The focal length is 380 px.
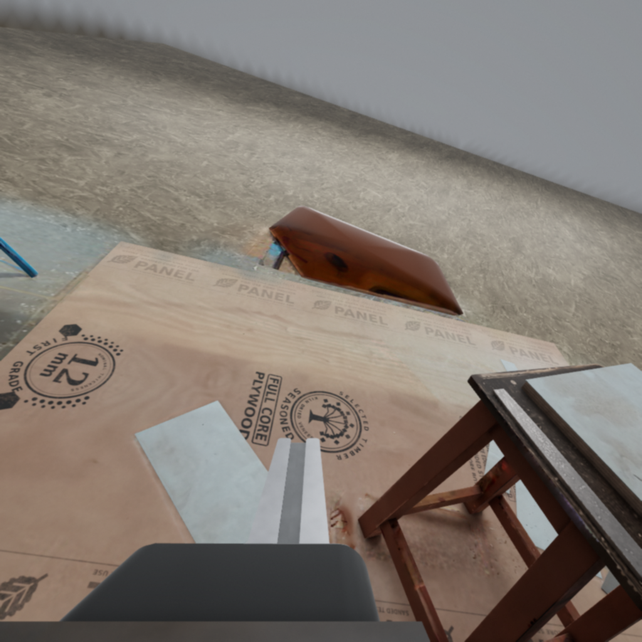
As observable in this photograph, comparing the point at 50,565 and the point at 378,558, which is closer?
the point at 50,565

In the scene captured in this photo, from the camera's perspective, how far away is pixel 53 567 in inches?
25.21

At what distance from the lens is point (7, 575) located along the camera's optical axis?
0.618 meters

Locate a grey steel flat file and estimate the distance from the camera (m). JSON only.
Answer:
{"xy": [580, 496], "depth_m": 0.420}

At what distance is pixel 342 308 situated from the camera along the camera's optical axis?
144.7 centimetres

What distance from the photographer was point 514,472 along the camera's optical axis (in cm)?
77.5

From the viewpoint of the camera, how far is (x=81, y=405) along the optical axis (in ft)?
2.886

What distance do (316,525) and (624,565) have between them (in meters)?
0.451

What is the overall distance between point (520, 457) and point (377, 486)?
0.472 m

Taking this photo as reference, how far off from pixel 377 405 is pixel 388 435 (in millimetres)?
99

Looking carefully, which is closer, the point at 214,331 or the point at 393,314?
the point at 214,331

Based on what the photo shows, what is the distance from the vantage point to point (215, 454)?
86.5 centimetres

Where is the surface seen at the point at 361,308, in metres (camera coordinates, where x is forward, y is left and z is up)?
(1.476, -0.155, 0.047)

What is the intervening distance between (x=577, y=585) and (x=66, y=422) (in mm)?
943

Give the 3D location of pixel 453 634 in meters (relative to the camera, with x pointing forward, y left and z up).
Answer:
(0.709, -0.245, -0.580)

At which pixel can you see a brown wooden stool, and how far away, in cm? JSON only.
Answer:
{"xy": [555, 594], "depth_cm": 44.6}

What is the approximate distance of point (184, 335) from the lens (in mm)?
1133

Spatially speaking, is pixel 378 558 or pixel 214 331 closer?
pixel 378 558

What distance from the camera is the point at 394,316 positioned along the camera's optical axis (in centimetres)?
149.0
